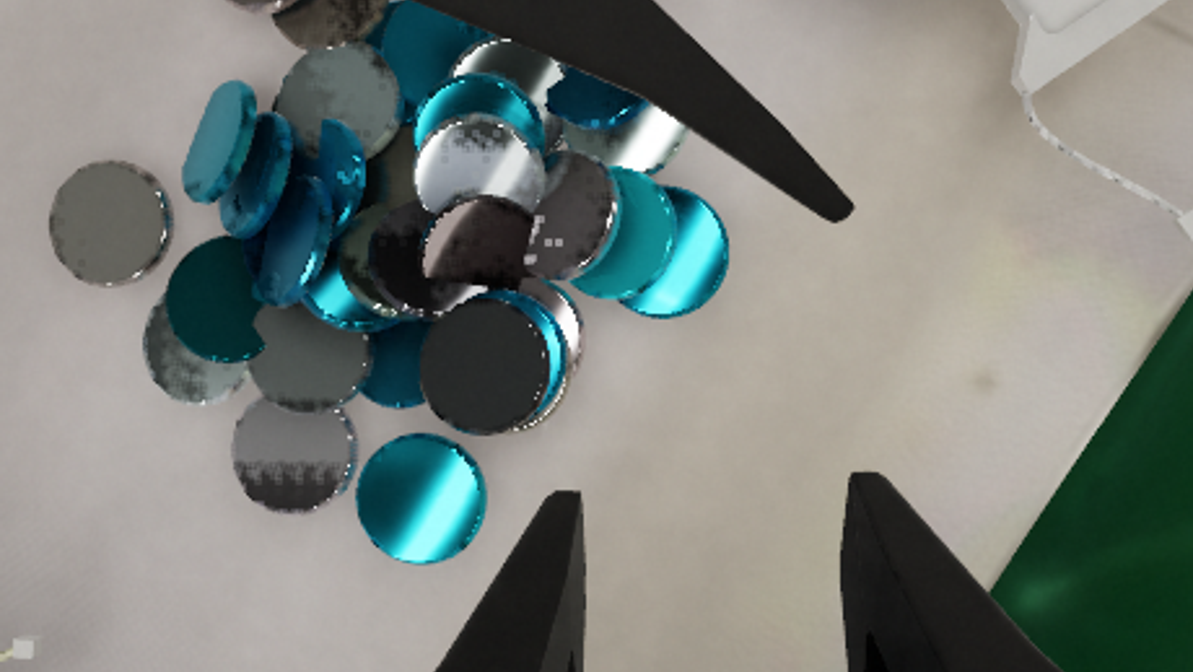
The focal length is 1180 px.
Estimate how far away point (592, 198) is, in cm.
23.8
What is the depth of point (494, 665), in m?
0.084
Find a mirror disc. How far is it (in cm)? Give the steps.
Location: (416, 494)
Edge pixels: (355, 499), (486, 499)
Size in pixels = 486 − 355 = 131 px
Physical size ≈ 2.7 cm
Distance from the camera = focal length × physical size / size in pixels = 1180 × 2.7 / 131 = 24.3 cm
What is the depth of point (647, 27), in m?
0.124
